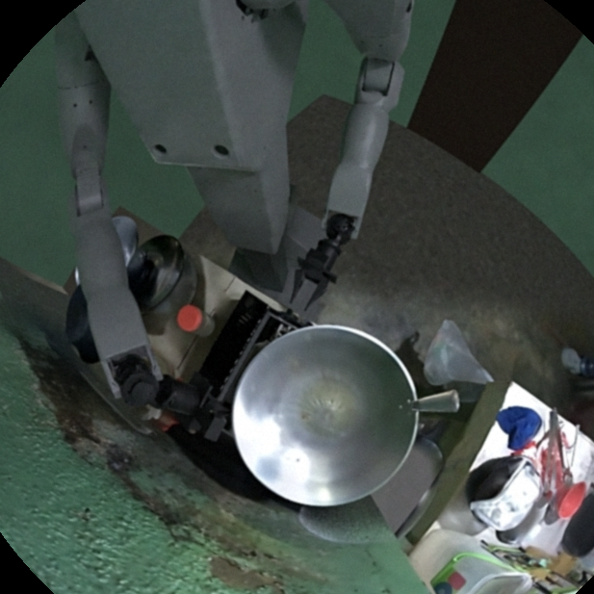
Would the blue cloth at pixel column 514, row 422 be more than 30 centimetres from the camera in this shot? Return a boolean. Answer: true
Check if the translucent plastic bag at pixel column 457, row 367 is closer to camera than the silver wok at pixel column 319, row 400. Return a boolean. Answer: false
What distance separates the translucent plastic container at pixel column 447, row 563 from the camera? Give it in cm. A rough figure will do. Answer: 32 centimetres
